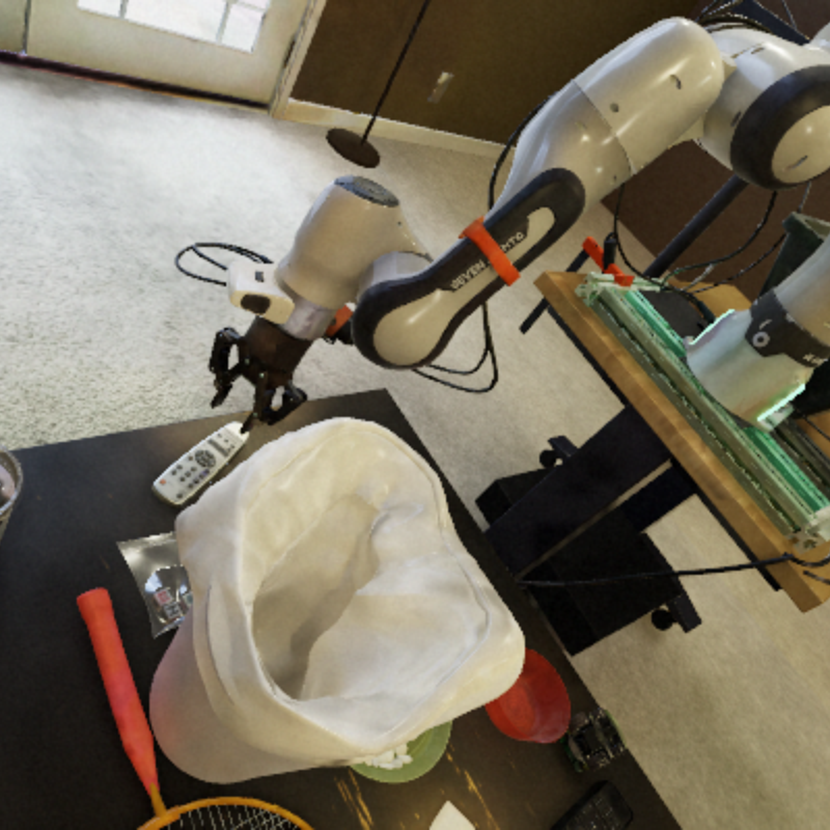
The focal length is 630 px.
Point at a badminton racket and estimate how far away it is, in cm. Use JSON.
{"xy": [140, 729], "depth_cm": 60.5}
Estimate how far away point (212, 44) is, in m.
2.211
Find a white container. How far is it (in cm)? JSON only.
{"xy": [316, 586], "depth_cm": 62.0}
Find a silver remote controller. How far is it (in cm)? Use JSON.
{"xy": [212, 455], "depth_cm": 84.4}
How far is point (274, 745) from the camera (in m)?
0.386
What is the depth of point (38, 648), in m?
0.629
